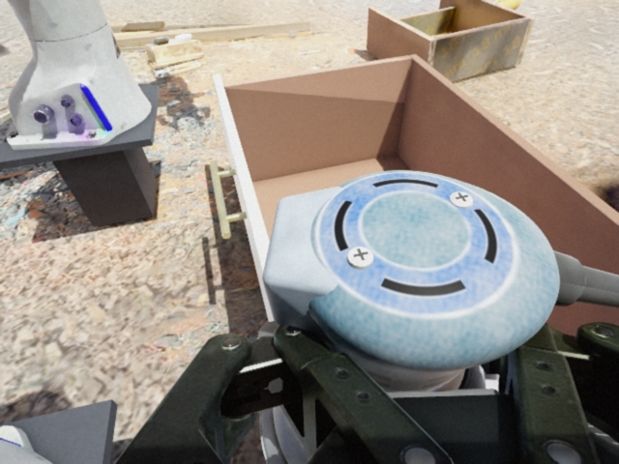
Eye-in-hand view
camera-to-spot at 523,319 distance: 10 centimeters
measured distance the spot at 287,213 to the spot at 523,319: 7 centimeters
the wooden offcut near 159,54 observed depth: 123 centimeters
the spot at 111,104 distance to camera: 60 centimeters
